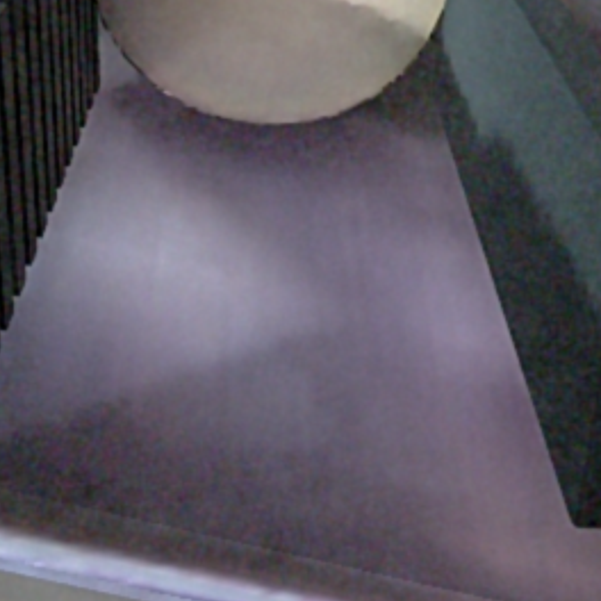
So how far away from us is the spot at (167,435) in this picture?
Estimated at 9.1 centimeters.
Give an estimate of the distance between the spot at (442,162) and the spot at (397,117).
Best guess: 0.8 centimeters.
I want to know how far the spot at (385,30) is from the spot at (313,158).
roughly 2.0 centimeters
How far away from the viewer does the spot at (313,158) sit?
I'd say 12.5 centimeters.
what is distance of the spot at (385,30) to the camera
That's 10.9 centimeters.
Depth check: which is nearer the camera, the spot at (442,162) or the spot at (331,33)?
Pretty sure it's the spot at (331,33).
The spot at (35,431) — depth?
The depth is 8.7 centimeters.
